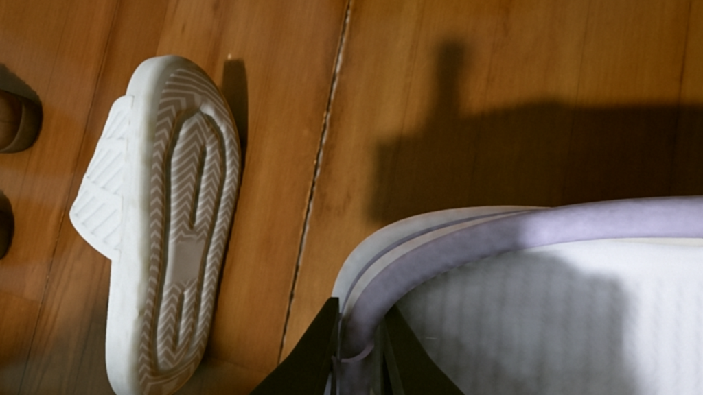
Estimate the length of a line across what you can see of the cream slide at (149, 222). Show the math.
True span: about 23.8 cm
Edge pixels: (115, 392), (183, 56)
Apparent span = sqrt((183 - 115)^2 + (392 - 56)^2) = 343 px
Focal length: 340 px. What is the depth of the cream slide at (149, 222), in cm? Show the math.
Distance = focal length * true span / apparent span = 340 * 23.8 / 343 = 23.6 cm
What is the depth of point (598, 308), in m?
0.09
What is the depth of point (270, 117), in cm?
32.5
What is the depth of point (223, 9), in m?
0.35
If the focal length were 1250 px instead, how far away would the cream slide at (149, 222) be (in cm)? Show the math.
Distance = focal length * true span / apparent span = 1250 * 23.8 / 343 = 86.7 cm
